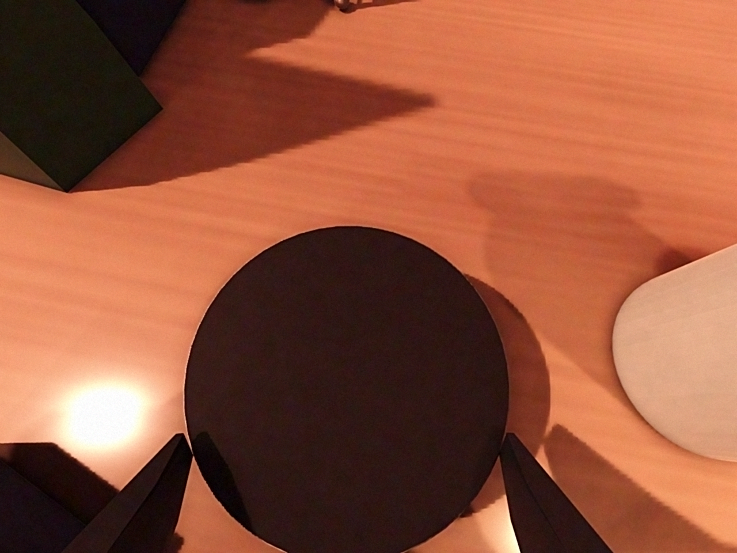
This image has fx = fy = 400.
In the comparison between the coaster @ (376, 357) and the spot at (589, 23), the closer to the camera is the coaster @ (376, 357).
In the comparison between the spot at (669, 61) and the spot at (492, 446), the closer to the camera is the spot at (492, 446).
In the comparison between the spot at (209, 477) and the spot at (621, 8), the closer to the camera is the spot at (209, 477).
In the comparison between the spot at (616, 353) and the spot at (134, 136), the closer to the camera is the spot at (616, 353).
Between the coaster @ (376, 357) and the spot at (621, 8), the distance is 24 centimetres.
